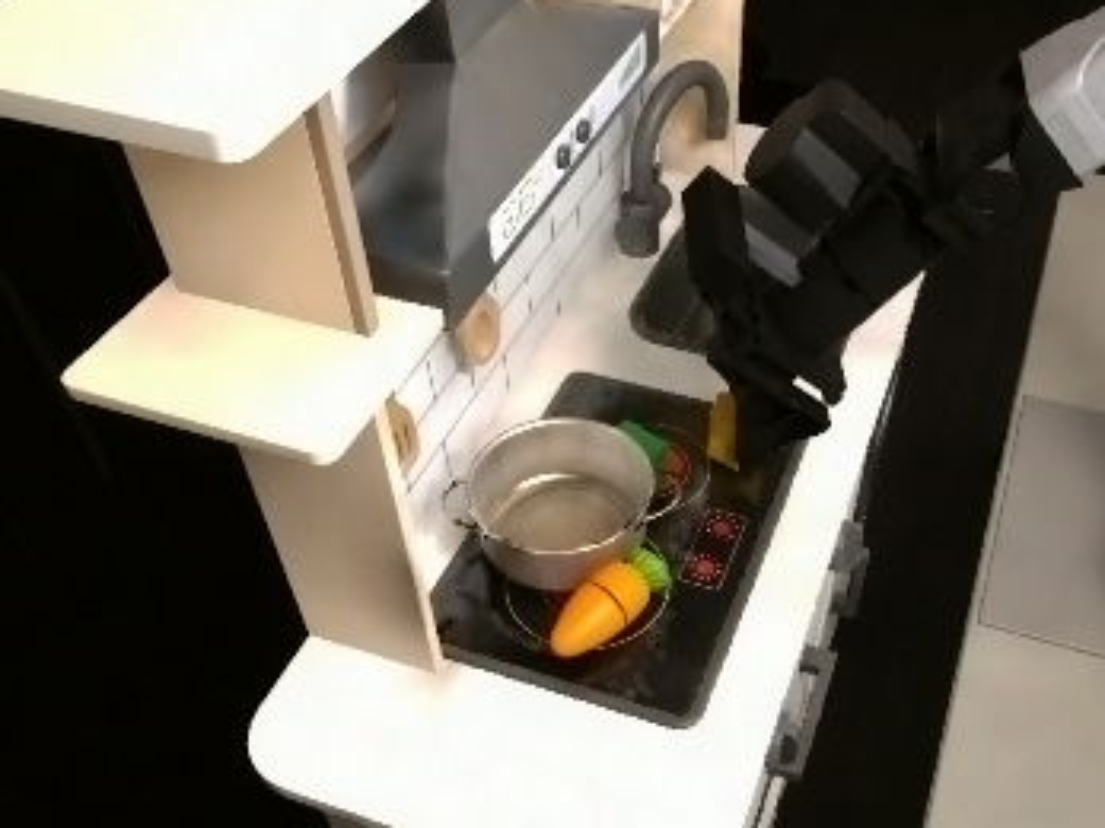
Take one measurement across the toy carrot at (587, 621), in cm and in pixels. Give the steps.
Physical span: about 4.8 cm
Opposite edges: (554, 655), (610, 599)
Apparent span = sqrt((610 - 554)^2 + (655 - 599)^2) = 79 px
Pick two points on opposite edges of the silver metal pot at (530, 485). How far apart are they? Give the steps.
Physical span: about 12.5 cm
Opposite edges: (494, 566), (626, 433)
Apparent span = sqrt((626 - 494)^2 + (566 - 433)^2) = 187 px
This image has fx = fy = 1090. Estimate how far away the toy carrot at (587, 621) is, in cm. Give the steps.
Distance = focal length * physical span / apparent span = 1090 * 4.8 / 79 = 66.2 cm
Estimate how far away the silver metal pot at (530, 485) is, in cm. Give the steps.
Distance = focal length * physical span / apparent span = 1090 * 12.5 / 187 = 72.9 cm
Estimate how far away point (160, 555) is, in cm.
144.8
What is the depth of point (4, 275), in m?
1.287
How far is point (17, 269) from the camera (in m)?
1.325
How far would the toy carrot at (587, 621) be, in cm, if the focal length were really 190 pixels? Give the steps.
Distance = focal length * physical span / apparent span = 190 * 4.8 / 79 = 11.5 cm
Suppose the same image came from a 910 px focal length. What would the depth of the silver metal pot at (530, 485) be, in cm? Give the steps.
Distance = focal length * physical span / apparent span = 910 * 12.5 / 187 = 60.8 cm
